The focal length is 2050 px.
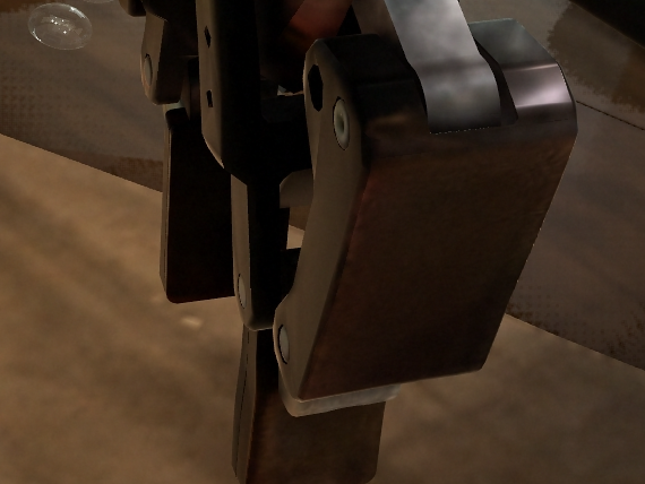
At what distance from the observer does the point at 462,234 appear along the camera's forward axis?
251mm

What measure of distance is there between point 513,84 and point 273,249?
59 mm

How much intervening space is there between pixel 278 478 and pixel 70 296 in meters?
0.188

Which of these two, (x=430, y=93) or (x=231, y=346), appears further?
(x=231, y=346)

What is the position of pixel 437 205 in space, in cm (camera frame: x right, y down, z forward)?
(1.4, -0.4, 24.4)

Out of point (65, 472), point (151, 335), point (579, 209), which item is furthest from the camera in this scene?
point (579, 209)

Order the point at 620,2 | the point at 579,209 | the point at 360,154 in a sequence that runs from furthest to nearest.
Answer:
1. the point at 579,209
2. the point at 620,2
3. the point at 360,154

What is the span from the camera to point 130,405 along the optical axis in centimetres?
47.2

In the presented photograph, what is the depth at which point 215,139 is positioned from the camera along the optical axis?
282mm

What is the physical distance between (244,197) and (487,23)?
1.98 inches

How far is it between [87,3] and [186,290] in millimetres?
293

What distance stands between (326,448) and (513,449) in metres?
0.187

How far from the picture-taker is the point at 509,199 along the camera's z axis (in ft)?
0.810

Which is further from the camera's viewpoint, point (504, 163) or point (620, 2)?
point (620, 2)

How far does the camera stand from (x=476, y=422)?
19.90 inches

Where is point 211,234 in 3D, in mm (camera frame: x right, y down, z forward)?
(-19, -1, 353)

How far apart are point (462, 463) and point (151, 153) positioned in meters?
0.142

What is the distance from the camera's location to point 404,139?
234mm

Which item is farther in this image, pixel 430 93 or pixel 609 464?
pixel 609 464

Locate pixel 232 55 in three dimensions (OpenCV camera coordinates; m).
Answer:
(-0.012, -0.025, 0.274)

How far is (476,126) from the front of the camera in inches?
9.39

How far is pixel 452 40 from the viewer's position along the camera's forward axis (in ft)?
0.799

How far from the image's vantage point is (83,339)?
0.488m
